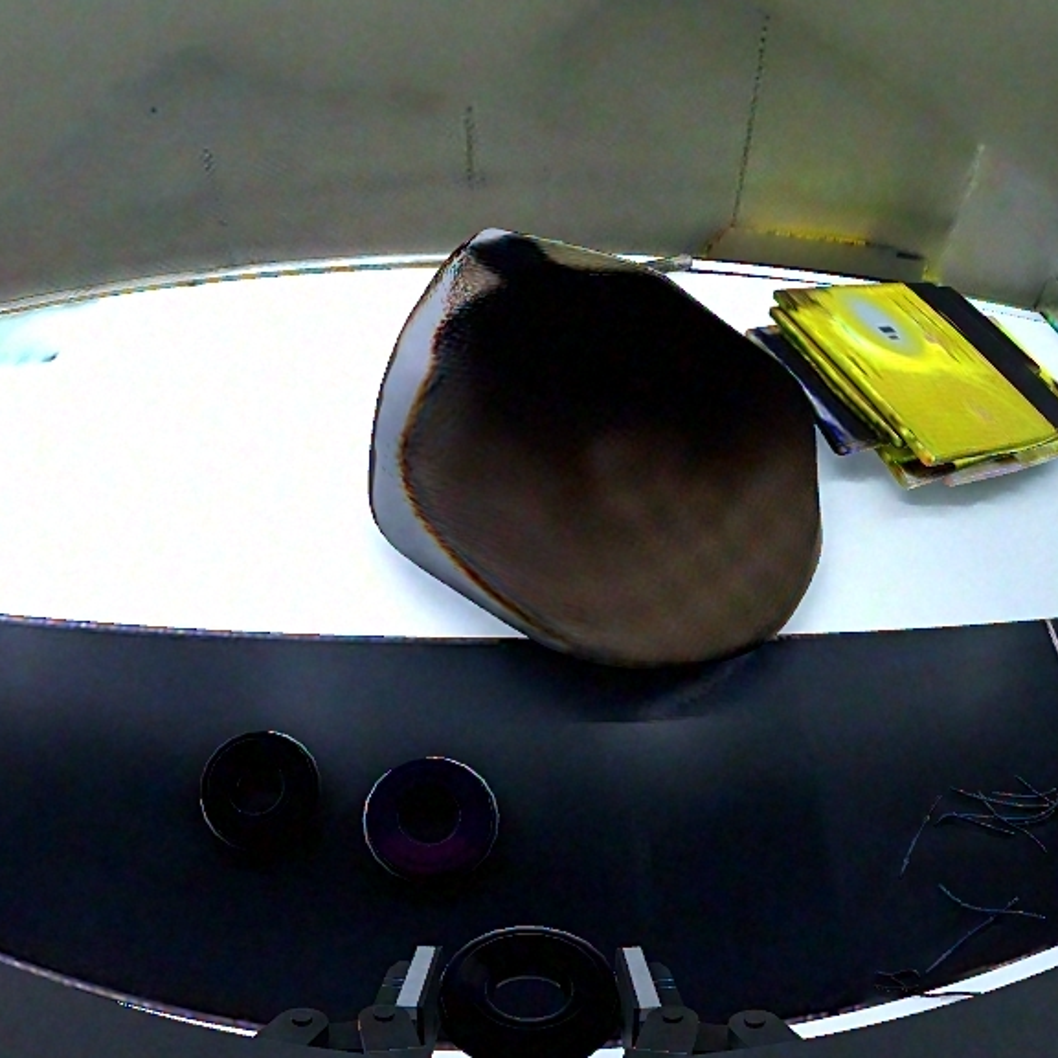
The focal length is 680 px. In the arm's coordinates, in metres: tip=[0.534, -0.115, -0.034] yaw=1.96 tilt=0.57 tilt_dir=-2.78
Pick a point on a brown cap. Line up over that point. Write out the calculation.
Brown cap: pixel (619, 542)
Spot straight below the gripper: (527, 988)
Gap right in the image ≈ 0.038 m
Gap up in the image ≈ 0.174 m
Image right, in the arm's axes = (cos(yaw), sin(yaw)) = (cos(1.96), sin(1.96)) = (-0.379, 0.925)
Image up, in the arm's axes = (-sin(yaw), cos(yaw)) = (-0.925, -0.379)
Move = gap right × image right + gap up × image up = 0.038 × (-0.379, 0.925) + 0.174 × (-0.925, -0.379) = (-0.175, -0.031) m
New position = tip + move = (0.534, -0.115) + (-0.175, -0.031) = (0.359, -0.146) m
Length of the move = √((-0.175)² + (-0.031)²) = 0.178 m
Lined up before moving (within 0.02 m)? 0.178 ≥ 0.02, so no
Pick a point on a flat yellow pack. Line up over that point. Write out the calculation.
Flat yellow pack: pixel (871, 331)
Spot straight below the gripper: (527, 988)
Gap right in the image ≈ 0.234 m
Gap up in the image ≈ 0.365 m
Image right, in the arm's axes = (cos(yaw), sin(yaw)) = (cos(1.96), sin(1.96)) = (-0.379, 0.925)
Image up, in the arm's axes = (-sin(yaw), cos(yaw)) = (-0.925, -0.379)
Move = gap right × image right + gap up × image up = 0.234 × (-0.379, 0.925) + 0.365 × (-0.925, -0.379) = (-0.426, 0.078) m
New position = tip + move = (0.534, -0.115) + (-0.426, 0.078) = (0.108, -0.037) m
Length of the move = √((-0.426)² + 0.078²) = 0.433 m
Lined up before moving (within 0.02 m)? 0.433 ≥ 0.02, so no
